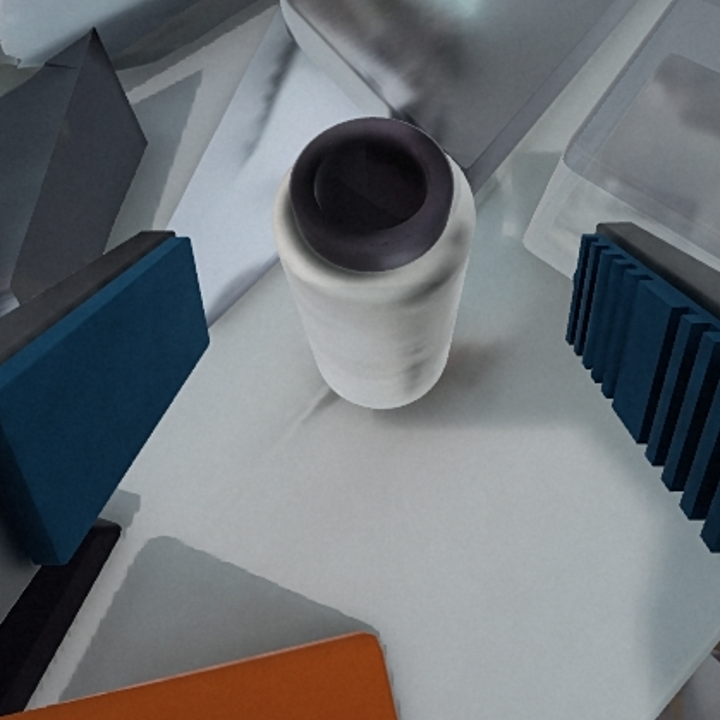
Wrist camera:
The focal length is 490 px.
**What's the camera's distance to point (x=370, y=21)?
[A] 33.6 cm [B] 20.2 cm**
B

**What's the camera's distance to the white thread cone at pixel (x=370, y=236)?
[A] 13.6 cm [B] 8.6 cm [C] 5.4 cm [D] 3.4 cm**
B

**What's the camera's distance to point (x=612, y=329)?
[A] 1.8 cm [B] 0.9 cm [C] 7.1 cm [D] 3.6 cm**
C

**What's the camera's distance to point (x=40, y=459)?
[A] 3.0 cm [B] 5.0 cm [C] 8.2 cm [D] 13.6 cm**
B

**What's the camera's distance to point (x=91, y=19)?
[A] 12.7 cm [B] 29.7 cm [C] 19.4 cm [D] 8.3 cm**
C

